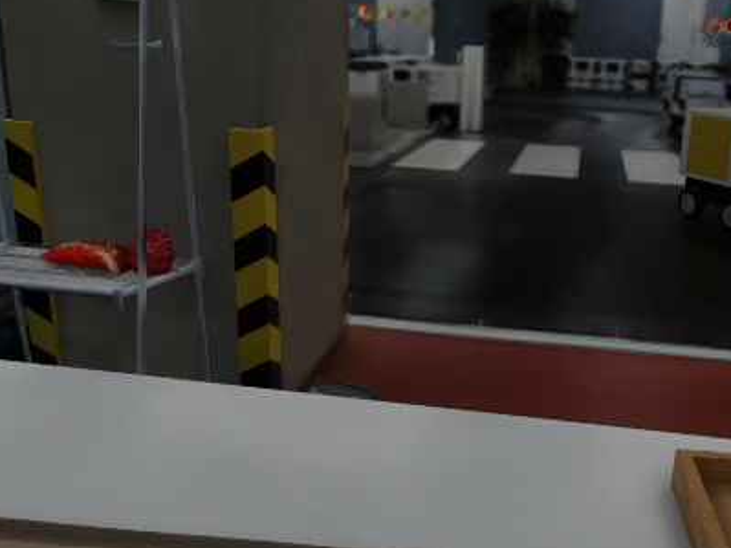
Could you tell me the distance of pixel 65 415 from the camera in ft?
1.95

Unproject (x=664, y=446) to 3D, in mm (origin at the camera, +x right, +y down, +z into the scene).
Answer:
(199, 116, 544)

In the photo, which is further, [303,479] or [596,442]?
[596,442]

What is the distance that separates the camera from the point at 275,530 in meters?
0.46

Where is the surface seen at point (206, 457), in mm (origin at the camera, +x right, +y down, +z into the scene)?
(-97, 115, 536)

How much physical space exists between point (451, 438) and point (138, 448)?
0.653 feet

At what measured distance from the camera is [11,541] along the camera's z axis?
44.7cm

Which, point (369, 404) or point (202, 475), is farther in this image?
point (369, 404)

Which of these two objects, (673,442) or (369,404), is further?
(369,404)

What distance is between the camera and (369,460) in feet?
1.74

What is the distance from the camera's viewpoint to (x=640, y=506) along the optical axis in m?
0.47

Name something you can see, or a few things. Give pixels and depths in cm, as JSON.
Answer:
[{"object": "rack", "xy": [121, 288], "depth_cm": 201.2}]

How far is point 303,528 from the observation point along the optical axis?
46.0cm

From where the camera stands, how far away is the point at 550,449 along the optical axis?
54.0 centimetres

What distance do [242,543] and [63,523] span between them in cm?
10.2

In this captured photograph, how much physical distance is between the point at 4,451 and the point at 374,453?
0.23m

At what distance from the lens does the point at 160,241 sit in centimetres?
210.0

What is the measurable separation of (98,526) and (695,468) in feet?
1.08
